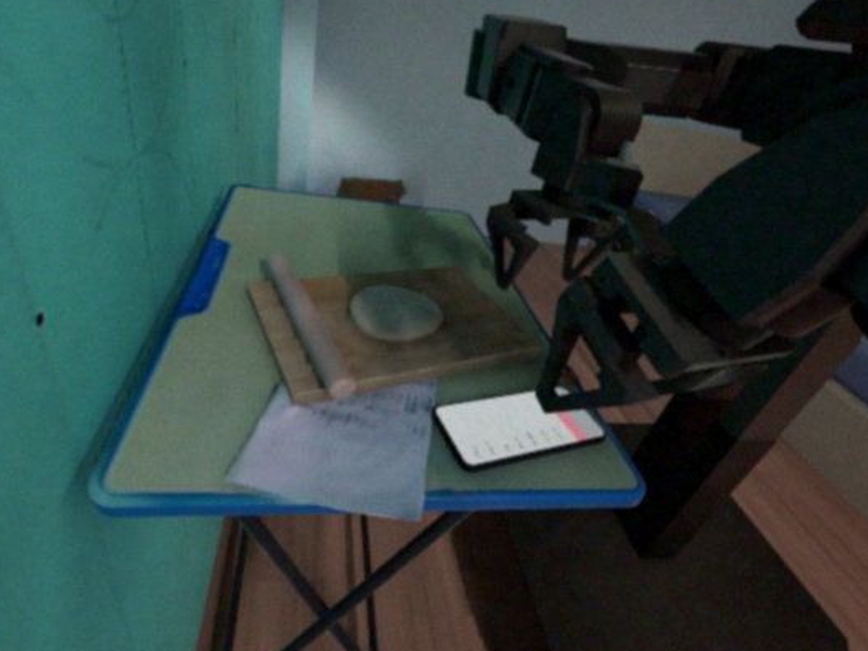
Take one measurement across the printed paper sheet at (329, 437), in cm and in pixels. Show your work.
Physical size ≈ 14.9 cm
Edge pixels: (254, 429), (427, 449)
Apparent size = sqrt((427 - 254)^2 + (449 - 429)^2) = 174 px
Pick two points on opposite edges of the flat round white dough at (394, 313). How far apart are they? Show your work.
Physical size ≈ 10.9 cm
Edge pixels: (349, 308), (443, 319)
Apparent size = sqrt((443 - 349)^2 + (319 - 308)^2) = 95 px
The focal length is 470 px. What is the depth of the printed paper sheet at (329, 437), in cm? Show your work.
Depth = focal length * physical size / apparent size = 470 * 14.9 / 174 = 40.2 cm
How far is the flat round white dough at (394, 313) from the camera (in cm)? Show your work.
Depth = focal length * physical size / apparent size = 470 * 10.9 / 95 = 53.9 cm
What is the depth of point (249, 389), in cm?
43.9
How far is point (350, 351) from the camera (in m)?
0.48
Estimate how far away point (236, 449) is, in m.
0.38
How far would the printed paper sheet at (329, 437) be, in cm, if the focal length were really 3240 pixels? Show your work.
Depth = focal length * physical size / apparent size = 3240 * 14.9 / 174 = 277.4 cm
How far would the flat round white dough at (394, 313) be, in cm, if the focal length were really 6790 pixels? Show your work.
Depth = focal length * physical size / apparent size = 6790 * 10.9 / 95 = 779.1 cm
